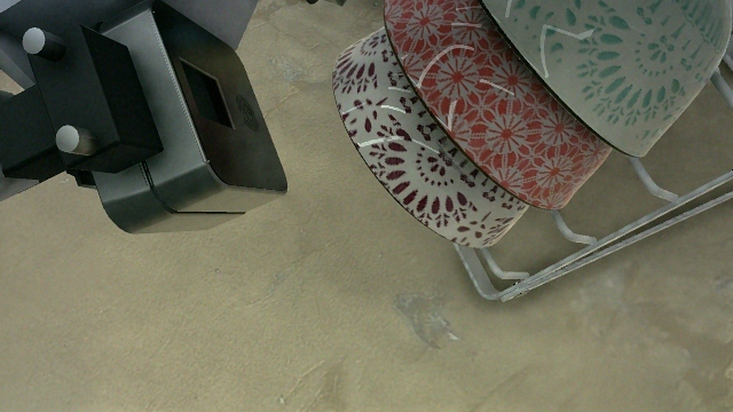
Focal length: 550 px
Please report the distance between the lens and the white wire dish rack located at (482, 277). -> 11.3in
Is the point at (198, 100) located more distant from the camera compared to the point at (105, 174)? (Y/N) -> Y
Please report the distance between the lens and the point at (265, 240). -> 12.3in
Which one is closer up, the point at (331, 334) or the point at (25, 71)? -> the point at (25, 71)
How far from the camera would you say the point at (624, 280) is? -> 11.3in
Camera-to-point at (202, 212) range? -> 4.5in
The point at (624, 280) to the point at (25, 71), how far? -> 11.0in
